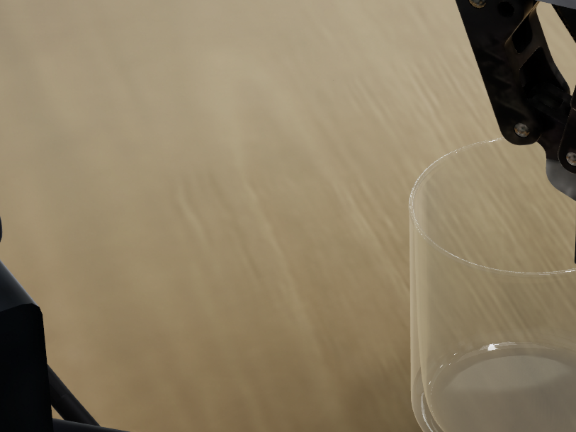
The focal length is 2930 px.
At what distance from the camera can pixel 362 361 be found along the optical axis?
1.058 metres

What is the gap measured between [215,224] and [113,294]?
57mm

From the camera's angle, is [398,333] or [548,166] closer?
[548,166]

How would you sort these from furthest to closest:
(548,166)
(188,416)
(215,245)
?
(215,245) > (188,416) > (548,166)

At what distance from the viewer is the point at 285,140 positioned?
1176 millimetres

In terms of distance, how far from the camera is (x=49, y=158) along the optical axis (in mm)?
1170

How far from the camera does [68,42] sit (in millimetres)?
1241

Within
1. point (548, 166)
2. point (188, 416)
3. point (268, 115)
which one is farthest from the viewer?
point (268, 115)

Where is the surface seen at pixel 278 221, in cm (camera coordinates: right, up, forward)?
(-0.4, -0.2, 113.0)

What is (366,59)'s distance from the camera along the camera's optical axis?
122.4 cm

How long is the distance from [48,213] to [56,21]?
0.142 metres

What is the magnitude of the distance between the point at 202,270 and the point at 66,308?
0.178 feet

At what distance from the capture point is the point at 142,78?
3.990 feet

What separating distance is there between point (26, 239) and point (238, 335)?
0.103 m

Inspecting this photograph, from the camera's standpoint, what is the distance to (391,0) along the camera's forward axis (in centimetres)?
126.2

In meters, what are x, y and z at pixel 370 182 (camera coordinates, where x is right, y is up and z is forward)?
(0.032, 0.013, 1.150)

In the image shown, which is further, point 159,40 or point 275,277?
point 159,40

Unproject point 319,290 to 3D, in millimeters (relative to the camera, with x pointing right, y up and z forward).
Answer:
(12, -28, 1093)

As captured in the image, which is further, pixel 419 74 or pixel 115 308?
pixel 419 74

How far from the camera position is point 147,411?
1038 millimetres

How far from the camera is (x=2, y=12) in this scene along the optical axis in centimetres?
126.2

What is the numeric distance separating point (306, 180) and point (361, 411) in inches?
5.72

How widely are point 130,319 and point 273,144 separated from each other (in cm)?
12.5
